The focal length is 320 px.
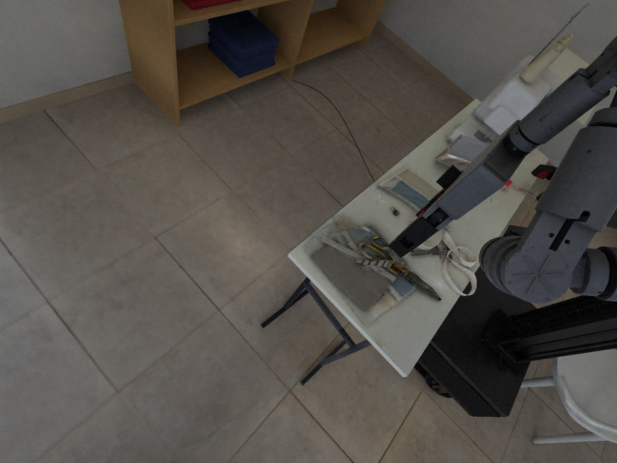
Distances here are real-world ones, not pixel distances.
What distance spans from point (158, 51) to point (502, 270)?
1697 millimetres

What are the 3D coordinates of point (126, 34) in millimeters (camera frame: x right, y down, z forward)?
(-917, -990, 1623)

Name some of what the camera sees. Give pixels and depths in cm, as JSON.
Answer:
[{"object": "thread cones", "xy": [537, 66], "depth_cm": 94.4}, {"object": "flat brown-grey panel", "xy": [335, 266], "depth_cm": 79.3}, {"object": "gold handled scissors", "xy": [412, 281], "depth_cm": 83.9}]

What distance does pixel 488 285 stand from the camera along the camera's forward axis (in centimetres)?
139.2

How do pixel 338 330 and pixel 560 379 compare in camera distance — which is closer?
pixel 338 330

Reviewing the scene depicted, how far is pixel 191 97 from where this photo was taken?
1.77 metres

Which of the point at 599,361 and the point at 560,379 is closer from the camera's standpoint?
the point at 560,379

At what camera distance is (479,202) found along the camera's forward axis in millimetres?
495

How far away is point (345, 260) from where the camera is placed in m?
0.81

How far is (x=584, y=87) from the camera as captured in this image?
0.39 meters

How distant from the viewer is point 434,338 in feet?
3.92

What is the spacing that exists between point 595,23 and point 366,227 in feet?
8.03

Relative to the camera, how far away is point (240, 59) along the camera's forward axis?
1.87 metres

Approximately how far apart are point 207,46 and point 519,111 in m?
1.78

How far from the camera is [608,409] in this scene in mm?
1238

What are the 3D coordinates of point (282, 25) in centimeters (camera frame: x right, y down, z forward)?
(-16.4, -132.2, 207.2)

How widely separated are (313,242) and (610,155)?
1.878ft

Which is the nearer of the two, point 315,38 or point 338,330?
point 338,330
